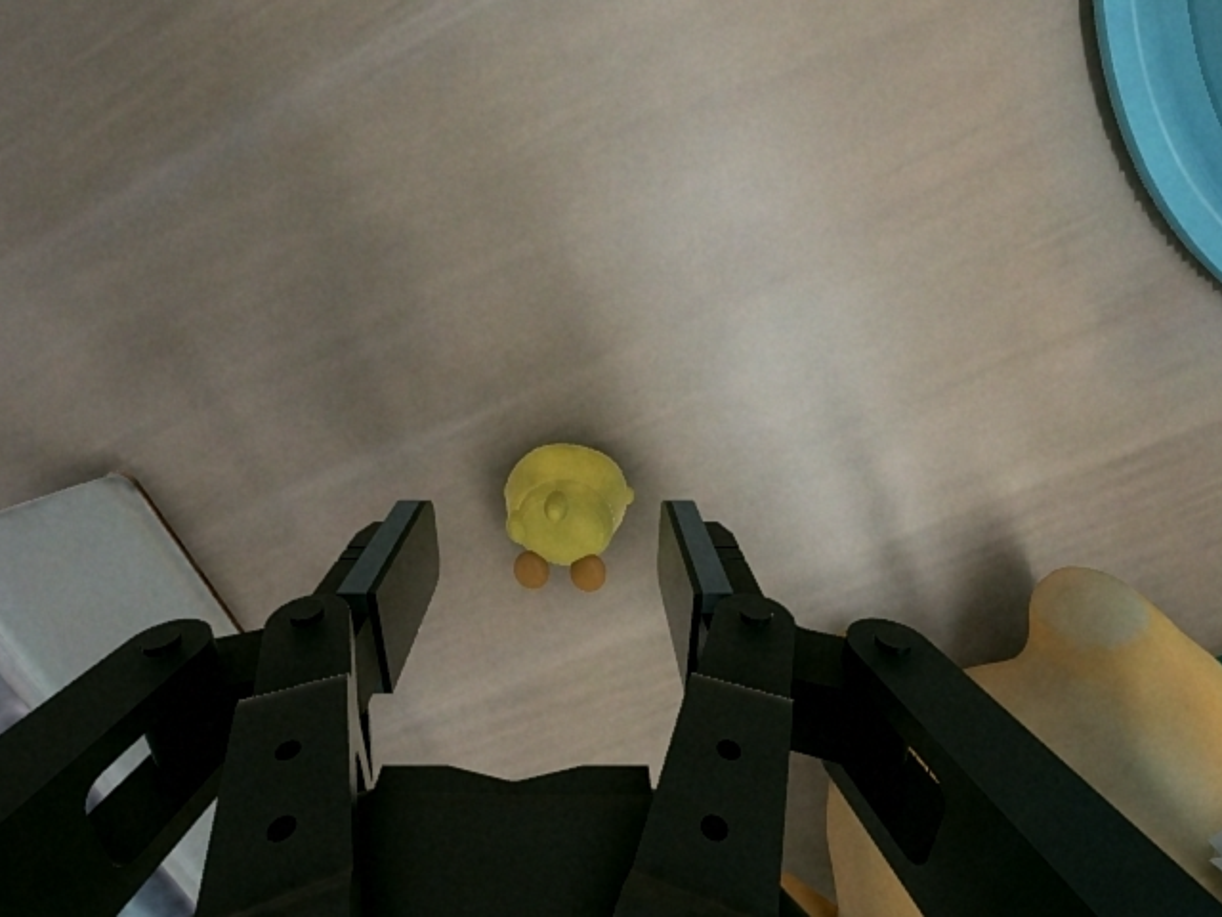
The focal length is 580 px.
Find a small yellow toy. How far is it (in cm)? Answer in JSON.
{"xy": [558, 495], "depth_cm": 14.0}
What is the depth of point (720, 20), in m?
0.140
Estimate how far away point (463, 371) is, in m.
0.163
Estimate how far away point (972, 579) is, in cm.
17.6
